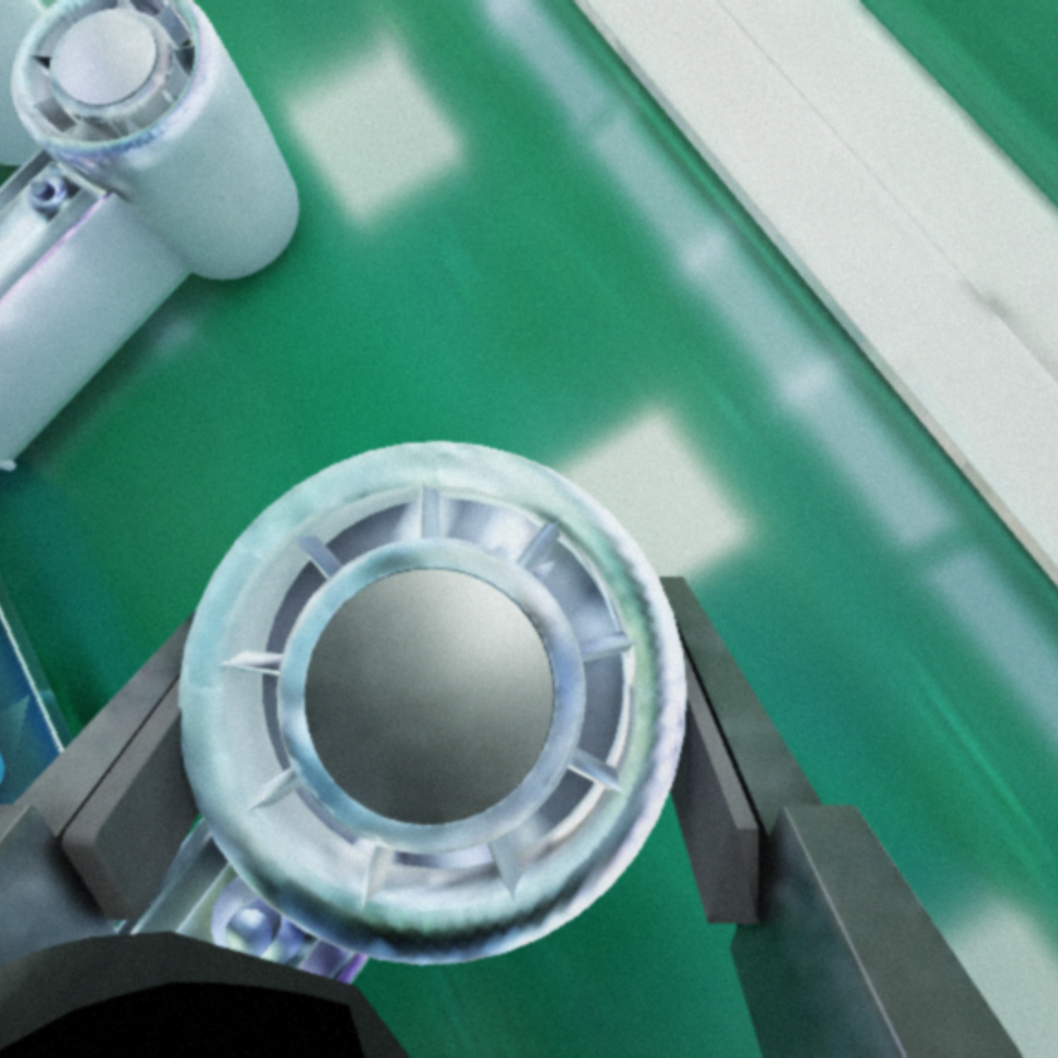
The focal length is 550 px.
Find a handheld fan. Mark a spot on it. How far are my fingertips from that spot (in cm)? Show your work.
Where the fingertips would meet: at (455, 619), depth ≈ 9.1 cm
Handheld fan: at (357, 665), depth ≈ 6.3 cm
Ahead = object depth - fingertip depth = 6.3 - 9.1 = -2.8 cm
Right of the fingertips ≈ -0.9 cm
Down from the fingertips ≈ 0.1 cm
Distance = √(ahead² + right² + down²) = √((-2.8)² + (-0.9)² + 0.1²) = 2.9 cm
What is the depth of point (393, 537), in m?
0.077
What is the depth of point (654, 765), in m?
0.063
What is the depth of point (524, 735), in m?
0.062
